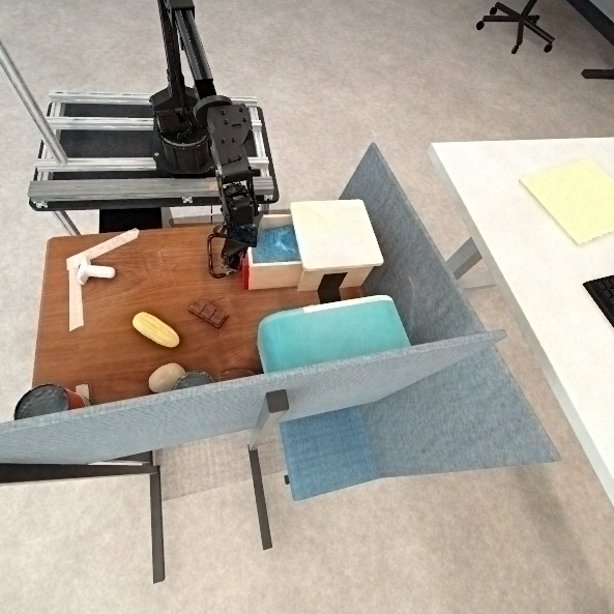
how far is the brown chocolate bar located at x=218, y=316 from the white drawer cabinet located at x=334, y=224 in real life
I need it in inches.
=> 10.8 inches
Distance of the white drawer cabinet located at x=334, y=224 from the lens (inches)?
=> 24.7 inches
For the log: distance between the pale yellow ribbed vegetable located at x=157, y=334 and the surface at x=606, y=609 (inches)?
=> 64.4 inches
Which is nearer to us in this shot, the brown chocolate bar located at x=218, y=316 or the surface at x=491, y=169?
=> the brown chocolate bar located at x=218, y=316
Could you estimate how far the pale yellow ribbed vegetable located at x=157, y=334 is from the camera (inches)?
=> 21.8 inches
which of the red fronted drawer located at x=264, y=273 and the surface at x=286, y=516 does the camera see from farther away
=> the surface at x=286, y=516
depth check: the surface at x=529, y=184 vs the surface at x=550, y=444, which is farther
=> the surface at x=529, y=184
